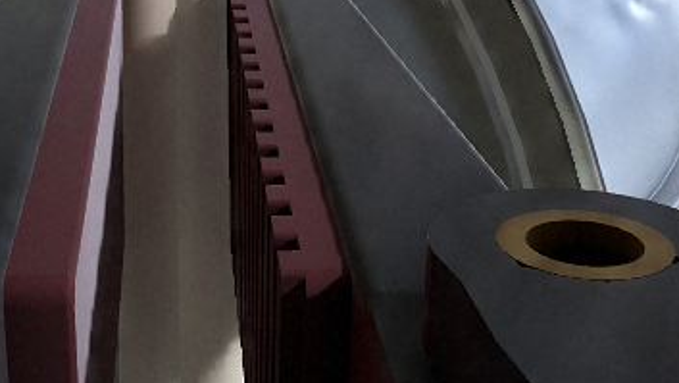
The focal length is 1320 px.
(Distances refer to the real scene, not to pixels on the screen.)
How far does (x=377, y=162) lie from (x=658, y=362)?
30mm

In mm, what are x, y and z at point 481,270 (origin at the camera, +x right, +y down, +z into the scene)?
(5, 3, 44)

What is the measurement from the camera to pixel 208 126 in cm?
11.1

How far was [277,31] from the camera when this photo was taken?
95 millimetres

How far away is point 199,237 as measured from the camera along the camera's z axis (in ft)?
0.362

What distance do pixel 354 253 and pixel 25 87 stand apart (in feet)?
0.096

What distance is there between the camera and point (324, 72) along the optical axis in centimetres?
8.2

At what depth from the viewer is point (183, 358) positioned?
11.1cm

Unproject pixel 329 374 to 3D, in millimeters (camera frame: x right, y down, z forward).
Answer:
(0, 8, 58)

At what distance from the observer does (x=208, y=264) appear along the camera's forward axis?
0.110 m

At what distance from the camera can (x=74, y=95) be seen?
80 mm

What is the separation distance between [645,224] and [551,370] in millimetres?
12

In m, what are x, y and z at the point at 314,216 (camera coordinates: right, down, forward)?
(-0.001, 0.001, 0.063)

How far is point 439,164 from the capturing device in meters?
0.067

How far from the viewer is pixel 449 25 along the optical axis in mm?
216
